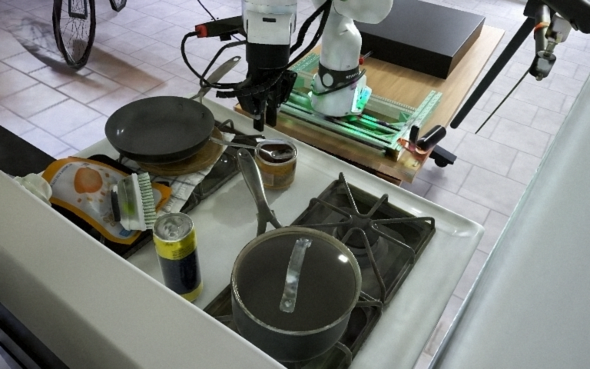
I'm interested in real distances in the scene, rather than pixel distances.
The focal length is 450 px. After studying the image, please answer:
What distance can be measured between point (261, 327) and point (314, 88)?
0.940 m

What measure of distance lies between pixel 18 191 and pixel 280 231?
32.4cm

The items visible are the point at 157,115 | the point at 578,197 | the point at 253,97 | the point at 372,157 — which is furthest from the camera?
the point at 372,157

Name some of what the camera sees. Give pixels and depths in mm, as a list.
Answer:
- steel spoon [277,155]: 884 mm
- grey frying pan [167,121]: 947 mm
- glass lid [304,290]: 548 mm
- grate [379,307]: 669 mm
- can [181,257]: 607 mm

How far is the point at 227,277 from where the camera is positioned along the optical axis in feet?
2.376

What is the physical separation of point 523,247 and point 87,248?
364mm

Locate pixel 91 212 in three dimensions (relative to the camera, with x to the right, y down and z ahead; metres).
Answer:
(-0.332, 0.046, 0.724)

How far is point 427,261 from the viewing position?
773mm

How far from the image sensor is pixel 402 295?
28.24 inches

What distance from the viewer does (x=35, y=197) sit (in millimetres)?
449

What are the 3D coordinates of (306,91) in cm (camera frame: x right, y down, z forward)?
(4.1, -31.8, 153.1)

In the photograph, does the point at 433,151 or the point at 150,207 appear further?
the point at 433,151

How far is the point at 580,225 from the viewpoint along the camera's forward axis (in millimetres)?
160

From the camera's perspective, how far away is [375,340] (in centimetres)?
65.5

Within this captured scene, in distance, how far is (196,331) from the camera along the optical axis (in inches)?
13.92

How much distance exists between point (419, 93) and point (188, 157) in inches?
38.57

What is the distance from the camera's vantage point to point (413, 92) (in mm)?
1560
